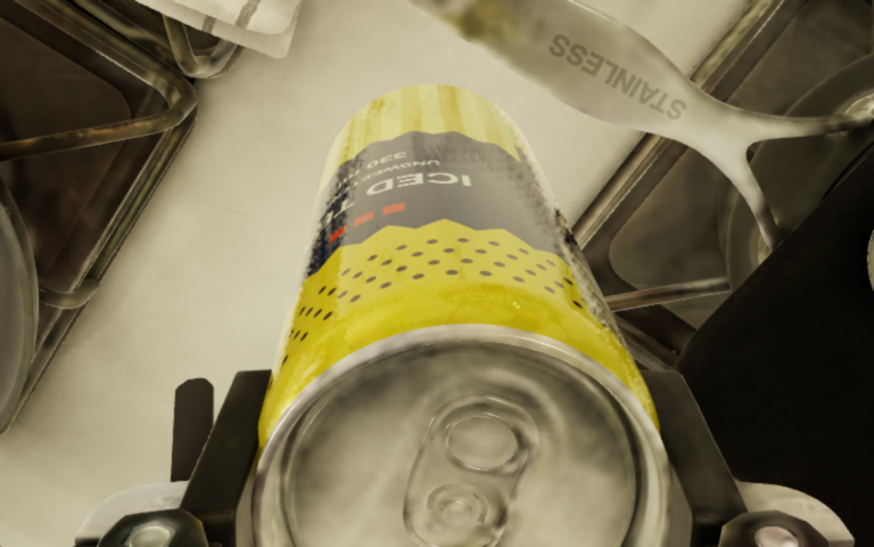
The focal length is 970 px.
Distance between end-effector fingertips and the stove grate at (204, 68)?
(A) 12.4 cm
(B) 18.9 cm
(C) 8.2 cm
(D) 28.8 cm
D
